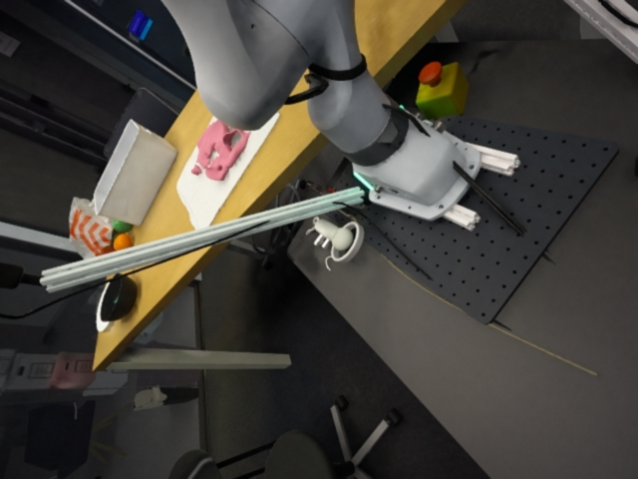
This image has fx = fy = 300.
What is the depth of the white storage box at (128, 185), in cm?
120.6
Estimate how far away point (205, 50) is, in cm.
32.1
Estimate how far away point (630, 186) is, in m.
0.391
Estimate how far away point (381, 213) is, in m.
0.632
